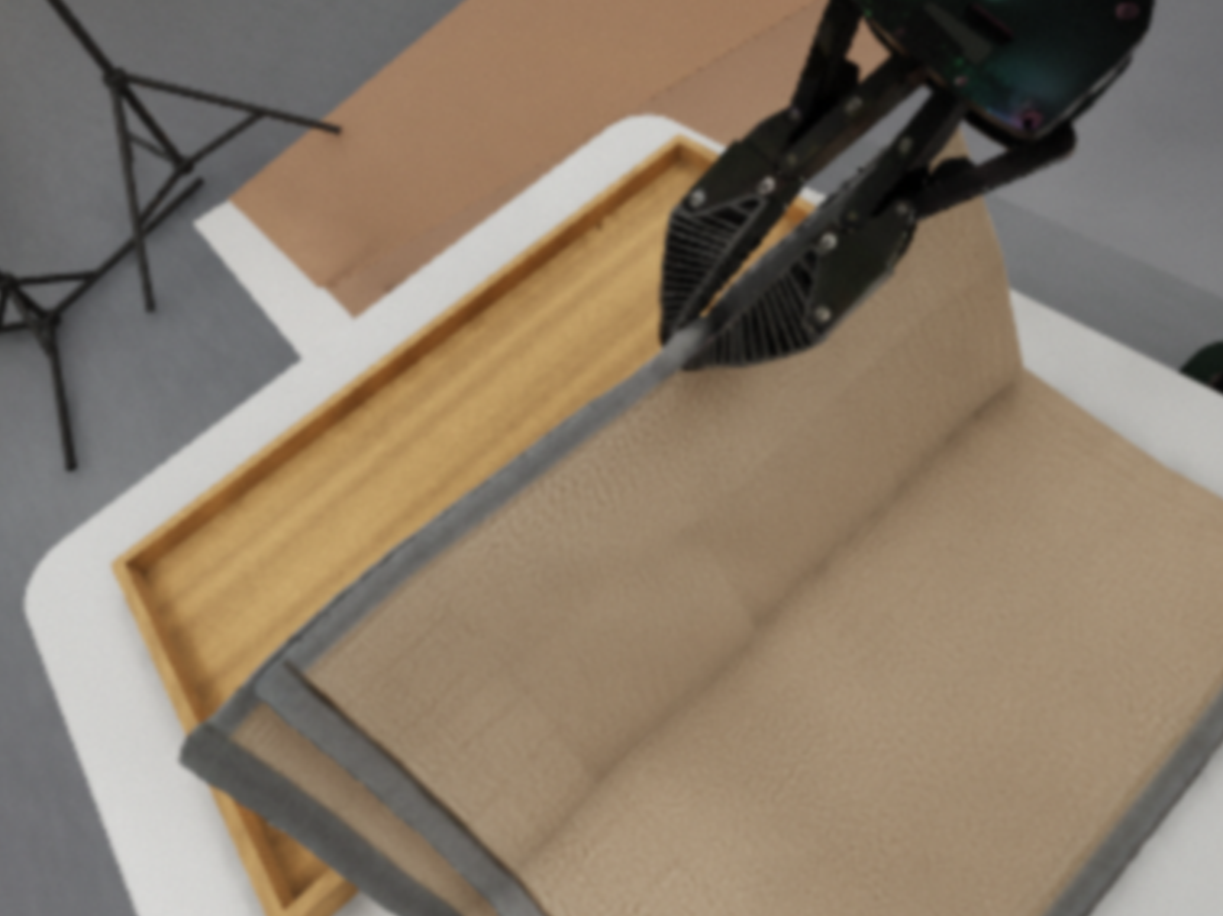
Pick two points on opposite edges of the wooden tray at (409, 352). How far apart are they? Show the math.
Physical size ≈ 48.2 cm
Opposite edges: (129, 565), (680, 148)
Size in pixels = sqrt((680 - 129)^2 + (565 - 148)^2) = 691 px
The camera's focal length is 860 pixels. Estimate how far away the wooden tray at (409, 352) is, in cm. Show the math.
Distance from the camera = focal length * physical size / size in pixels = 860 * 48.2 / 691 = 60.0 cm
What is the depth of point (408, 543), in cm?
33.4
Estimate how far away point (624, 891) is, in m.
0.378
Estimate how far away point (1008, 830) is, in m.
0.364
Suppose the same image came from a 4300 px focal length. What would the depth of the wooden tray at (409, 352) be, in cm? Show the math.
Distance from the camera = focal length * physical size / size in pixels = 4300 * 48.2 / 691 = 299.9 cm
